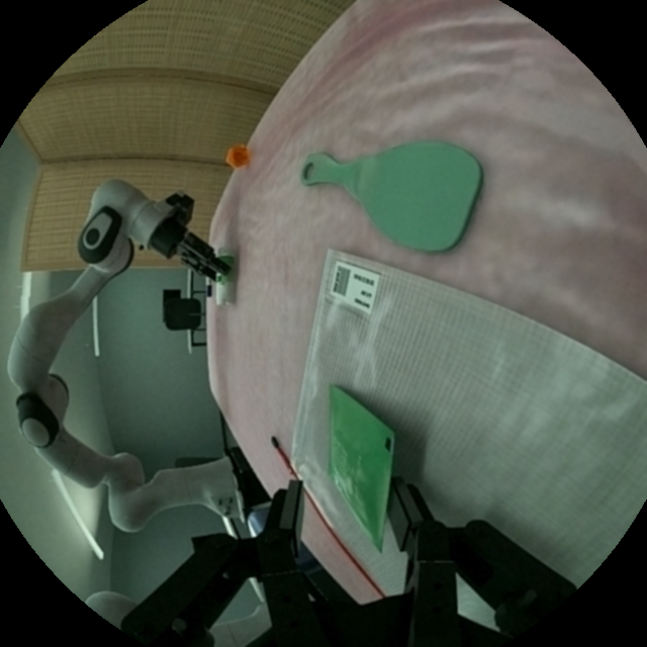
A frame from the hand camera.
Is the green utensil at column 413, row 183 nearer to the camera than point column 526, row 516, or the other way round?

point column 526, row 516

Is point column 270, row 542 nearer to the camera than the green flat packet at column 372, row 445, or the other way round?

point column 270, row 542

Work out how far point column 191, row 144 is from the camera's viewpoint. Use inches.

29.5 inches

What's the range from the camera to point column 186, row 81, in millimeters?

421 millimeters

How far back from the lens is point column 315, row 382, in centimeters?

19.9 centimeters

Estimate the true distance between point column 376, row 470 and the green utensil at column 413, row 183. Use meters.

0.148 meters

